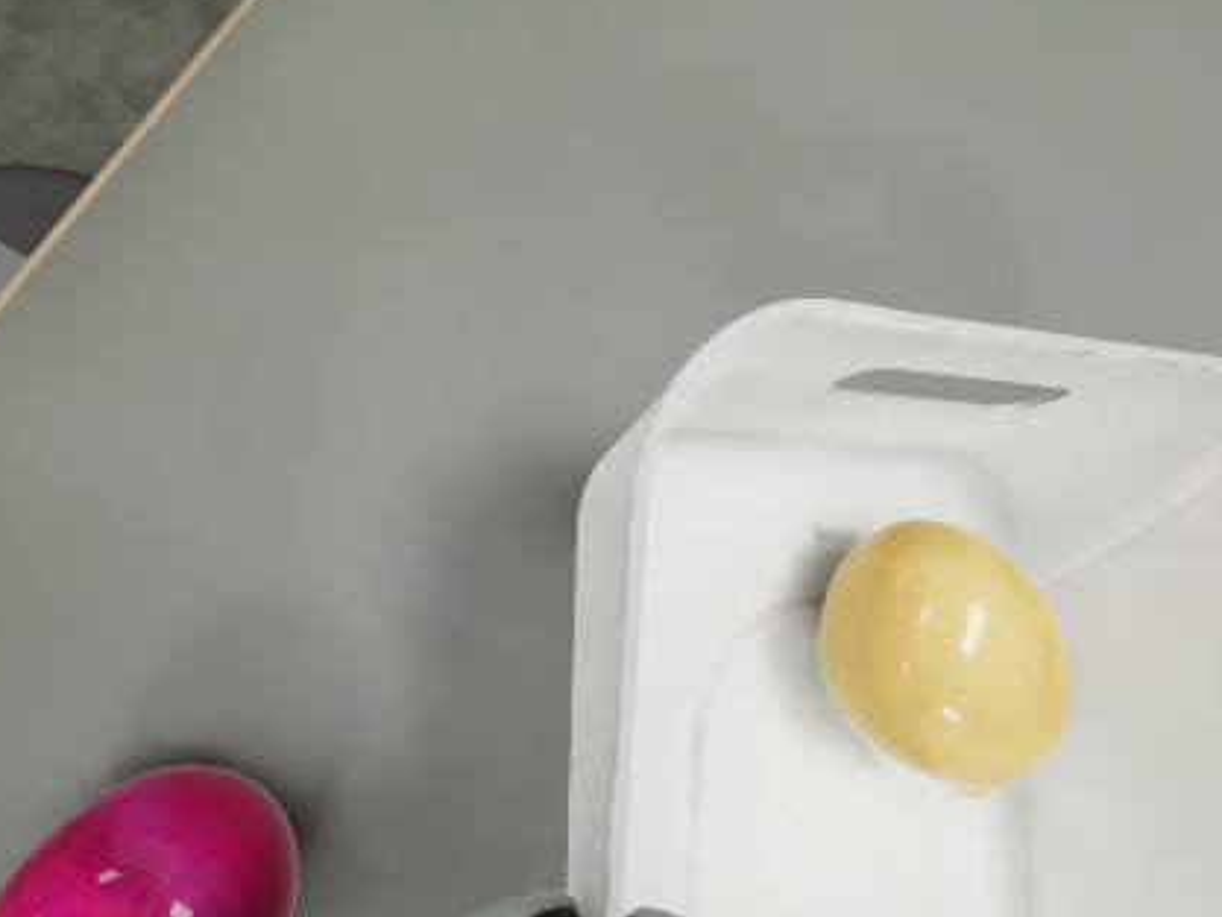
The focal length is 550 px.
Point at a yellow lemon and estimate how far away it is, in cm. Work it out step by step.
Pixel: (983, 698)
Edges: (864, 739), (1026, 577)
Size in the image = √((1026 − 864)² + (739 − 577)²) = 229 px
Physical size ≈ 6.6 cm
Depth = focal length × physical size ÷ size in the image = 550 × 6.6 ÷ 229 = 15.9 cm
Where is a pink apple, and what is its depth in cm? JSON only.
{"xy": [124, 877], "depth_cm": 14.3}
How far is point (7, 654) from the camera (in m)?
0.198
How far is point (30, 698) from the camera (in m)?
0.198
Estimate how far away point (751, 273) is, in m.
0.260
